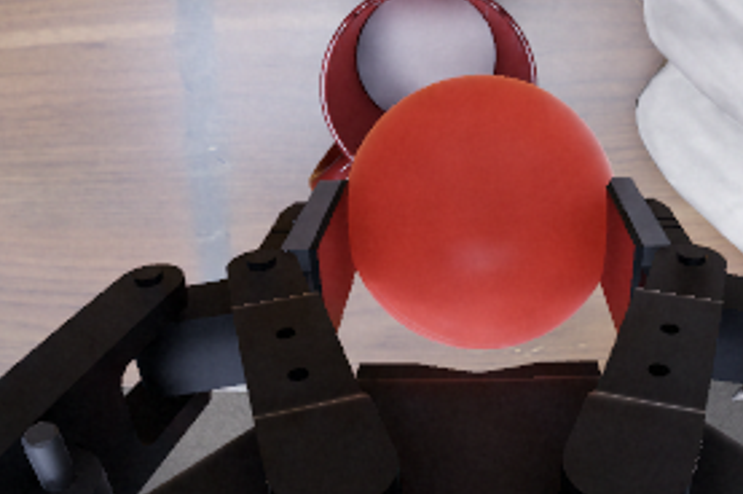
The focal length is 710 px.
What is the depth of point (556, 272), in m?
0.14
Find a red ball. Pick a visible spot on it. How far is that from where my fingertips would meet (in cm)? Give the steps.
Where the fingertips would meet: at (475, 225), depth ≈ 15.3 cm
Red ball: at (489, 183), depth ≈ 13.0 cm
Ahead = object depth - fingertip depth = 13.0 - 15.3 = -2.3 cm
Right of the fingertips ≈ 0.2 cm
Down from the fingertips ≈ -0.9 cm
Distance = √(ahead² + right² + down²) = √((-2.3)² + 0.2² + (-0.9)²) = 2.5 cm
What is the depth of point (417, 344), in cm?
40.3
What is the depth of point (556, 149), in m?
0.14
